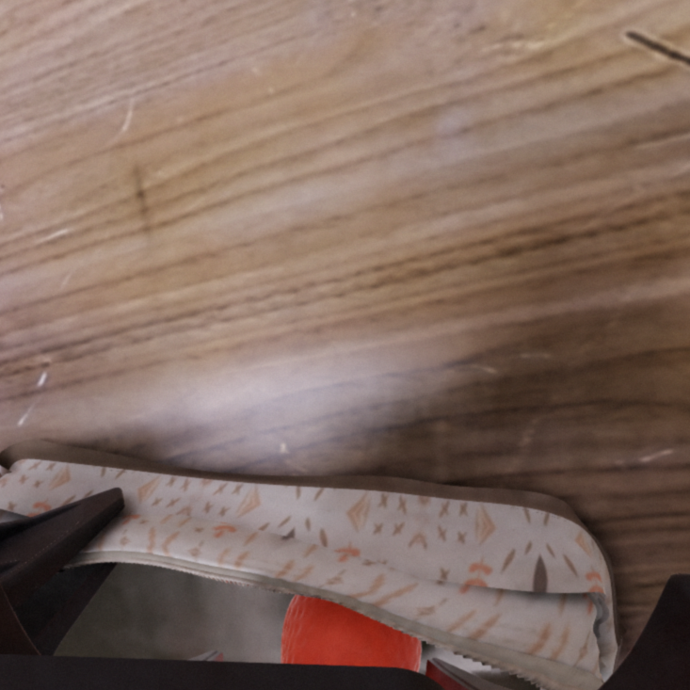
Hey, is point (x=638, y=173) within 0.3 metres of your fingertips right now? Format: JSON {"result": true}
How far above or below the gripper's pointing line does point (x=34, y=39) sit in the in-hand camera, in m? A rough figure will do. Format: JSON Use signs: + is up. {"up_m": 0.16}
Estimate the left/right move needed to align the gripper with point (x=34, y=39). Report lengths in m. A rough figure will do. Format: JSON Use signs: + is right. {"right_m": -0.10}
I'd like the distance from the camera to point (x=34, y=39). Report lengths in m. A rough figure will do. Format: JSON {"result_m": 0.20}
